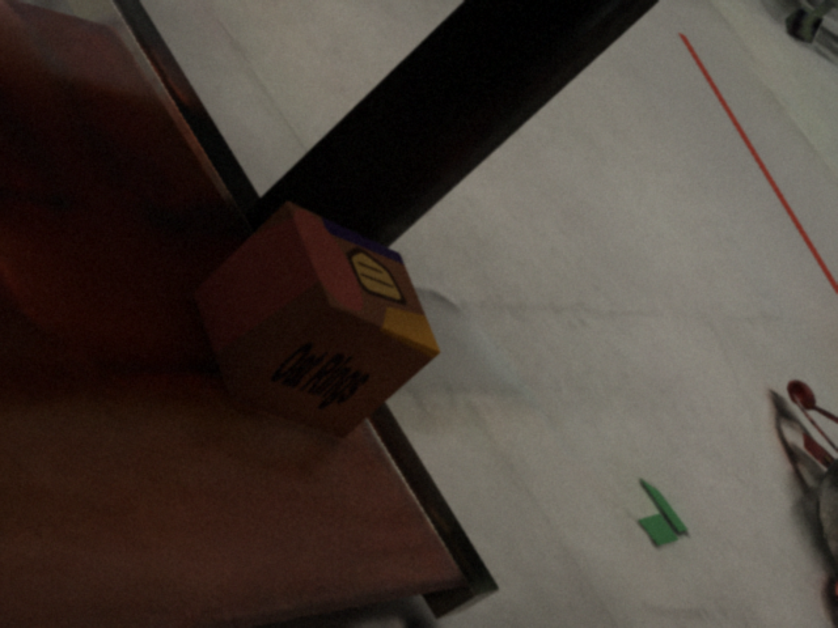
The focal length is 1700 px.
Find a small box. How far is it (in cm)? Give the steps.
Pixel: (293, 343)
Edge pixels: (239, 248), (387, 399)
Apparent span = sqrt((387 - 239)^2 + (399 - 248)^2) = 211 px
Actual span ≈ 10.8 cm
Distance = focal length * actual span / apparent span = 1700 * 10.8 / 211 = 87.0 cm
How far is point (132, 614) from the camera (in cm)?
68.1
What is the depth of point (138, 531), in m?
0.718
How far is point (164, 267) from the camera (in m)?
0.879
